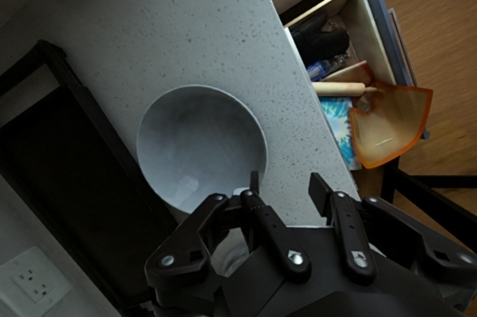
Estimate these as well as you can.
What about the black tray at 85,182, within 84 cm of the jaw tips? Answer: yes
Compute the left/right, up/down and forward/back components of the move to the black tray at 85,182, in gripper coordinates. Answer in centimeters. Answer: Move the gripper 32.0 cm left, 7.4 cm down and 15.9 cm forward.
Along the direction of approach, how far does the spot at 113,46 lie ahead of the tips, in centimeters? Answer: Around 17.9 cm forward.
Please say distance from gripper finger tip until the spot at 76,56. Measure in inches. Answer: That's about 14.7 in.
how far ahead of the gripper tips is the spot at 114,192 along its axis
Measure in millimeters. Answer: Approx. 151 mm.
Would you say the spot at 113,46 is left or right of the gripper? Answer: Looks like left.
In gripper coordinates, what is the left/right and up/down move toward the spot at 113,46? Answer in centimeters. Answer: To line the gripper up with the spot at 113,46 in its own frame, it should move 23.4 cm left and 14.2 cm up.
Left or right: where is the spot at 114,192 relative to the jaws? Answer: I'm going with left.
